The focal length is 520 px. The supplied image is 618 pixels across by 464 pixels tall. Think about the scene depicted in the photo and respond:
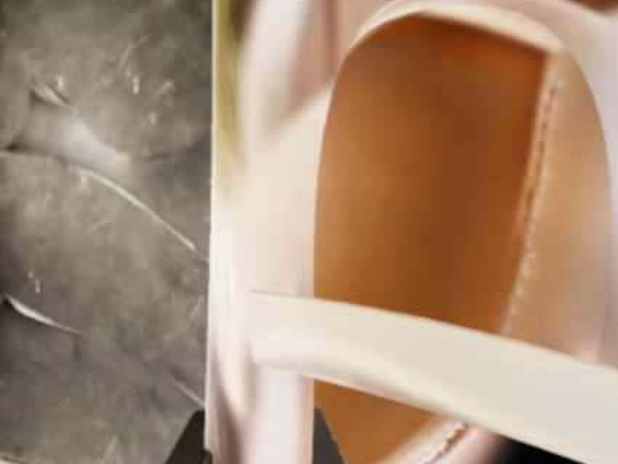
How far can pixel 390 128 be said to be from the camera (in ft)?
0.385

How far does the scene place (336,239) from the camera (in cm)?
11.9

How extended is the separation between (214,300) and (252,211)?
0.64 inches

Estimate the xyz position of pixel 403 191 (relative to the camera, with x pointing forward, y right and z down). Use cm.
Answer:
(11.9, 2.0, -0.9)

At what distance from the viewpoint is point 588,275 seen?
12.2cm

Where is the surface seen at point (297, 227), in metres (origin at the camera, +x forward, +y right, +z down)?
(0.076, -0.002, -0.001)

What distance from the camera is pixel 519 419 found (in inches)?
2.16

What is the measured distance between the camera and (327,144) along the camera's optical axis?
116mm

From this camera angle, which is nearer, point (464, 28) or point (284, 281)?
point (284, 281)

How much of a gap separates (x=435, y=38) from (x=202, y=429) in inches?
3.60

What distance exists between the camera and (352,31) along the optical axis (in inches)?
3.05

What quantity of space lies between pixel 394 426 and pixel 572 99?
8.1 centimetres

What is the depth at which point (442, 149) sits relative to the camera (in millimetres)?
118

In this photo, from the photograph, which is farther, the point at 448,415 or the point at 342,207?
the point at 342,207

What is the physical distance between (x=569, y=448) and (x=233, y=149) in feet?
0.182

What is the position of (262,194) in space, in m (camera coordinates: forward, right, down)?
(0.076, -0.007, -0.006)

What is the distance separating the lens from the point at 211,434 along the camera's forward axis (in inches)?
3.19

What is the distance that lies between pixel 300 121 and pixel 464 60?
0.056 meters

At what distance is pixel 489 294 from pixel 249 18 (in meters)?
0.080

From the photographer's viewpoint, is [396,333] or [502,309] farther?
[502,309]

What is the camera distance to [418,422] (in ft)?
0.410
